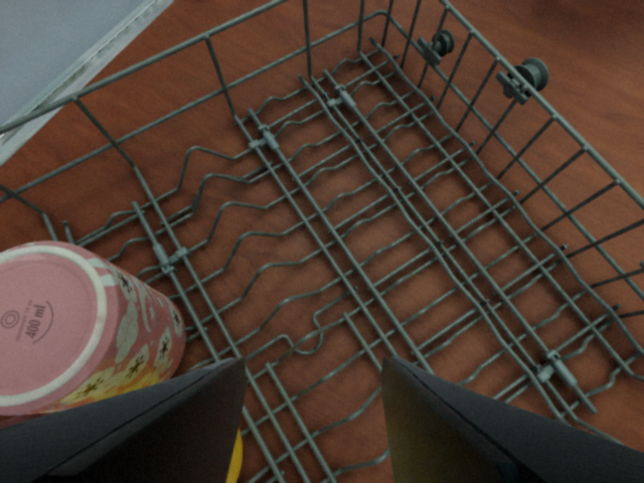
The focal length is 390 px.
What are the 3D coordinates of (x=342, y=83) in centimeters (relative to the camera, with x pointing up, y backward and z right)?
(15.8, -38.6, 2.1)

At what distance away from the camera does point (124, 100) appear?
378mm

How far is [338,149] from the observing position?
362mm

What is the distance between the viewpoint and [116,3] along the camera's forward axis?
425 mm

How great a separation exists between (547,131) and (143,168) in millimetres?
382

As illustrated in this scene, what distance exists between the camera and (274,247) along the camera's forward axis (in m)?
0.331

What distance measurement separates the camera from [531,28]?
41.0 cm

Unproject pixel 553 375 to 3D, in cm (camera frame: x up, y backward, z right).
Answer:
(-10.4, -29.9, 17.9)

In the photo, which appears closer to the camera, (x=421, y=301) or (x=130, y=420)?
(x=130, y=420)

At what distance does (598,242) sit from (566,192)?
0.081 metres

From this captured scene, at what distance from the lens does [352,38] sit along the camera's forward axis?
0.404 metres

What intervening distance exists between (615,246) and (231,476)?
352 millimetres

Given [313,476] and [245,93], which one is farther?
[245,93]

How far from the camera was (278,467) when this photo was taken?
0.269 meters

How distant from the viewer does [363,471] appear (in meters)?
0.278

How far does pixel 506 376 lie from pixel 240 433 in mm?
204

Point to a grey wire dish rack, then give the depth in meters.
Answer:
[532, 72], 0.269 meters

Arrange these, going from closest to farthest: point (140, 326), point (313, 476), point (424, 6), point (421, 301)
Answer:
point (140, 326)
point (313, 476)
point (421, 301)
point (424, 6)
